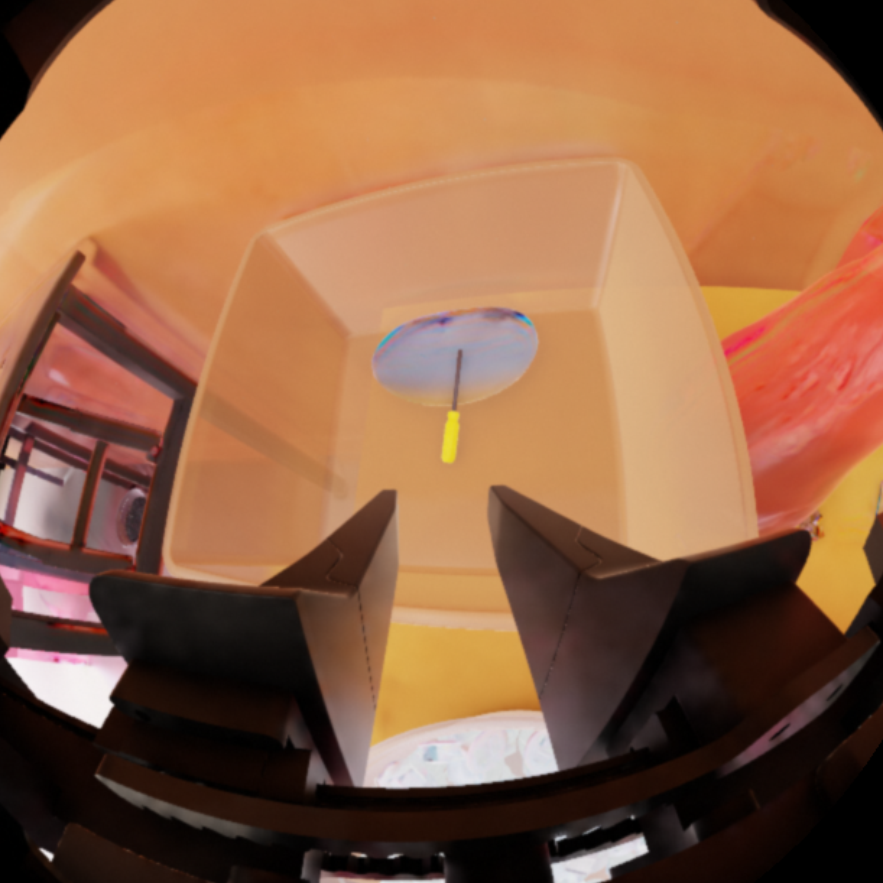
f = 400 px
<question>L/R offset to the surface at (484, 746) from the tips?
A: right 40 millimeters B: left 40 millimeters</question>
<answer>A</answer>
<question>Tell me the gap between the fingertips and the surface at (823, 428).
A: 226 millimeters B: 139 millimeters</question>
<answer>A</answer>
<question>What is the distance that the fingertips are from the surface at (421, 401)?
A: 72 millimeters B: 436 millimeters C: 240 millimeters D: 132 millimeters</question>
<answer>C</answer>
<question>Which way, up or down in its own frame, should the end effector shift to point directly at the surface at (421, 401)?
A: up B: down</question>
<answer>B</answer>
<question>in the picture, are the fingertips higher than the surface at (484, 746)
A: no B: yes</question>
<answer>B</answer>
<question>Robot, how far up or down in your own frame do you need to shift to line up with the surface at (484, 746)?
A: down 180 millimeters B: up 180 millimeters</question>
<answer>A</answer>
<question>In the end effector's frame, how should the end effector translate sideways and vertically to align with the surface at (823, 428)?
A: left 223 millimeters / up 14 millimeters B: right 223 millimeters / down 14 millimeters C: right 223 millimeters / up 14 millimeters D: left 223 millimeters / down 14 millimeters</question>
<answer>C</answer>
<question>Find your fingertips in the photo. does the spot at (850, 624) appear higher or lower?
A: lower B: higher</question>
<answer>A</answer>
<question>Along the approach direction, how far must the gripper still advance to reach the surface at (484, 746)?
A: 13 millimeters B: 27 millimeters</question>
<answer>A</answer>
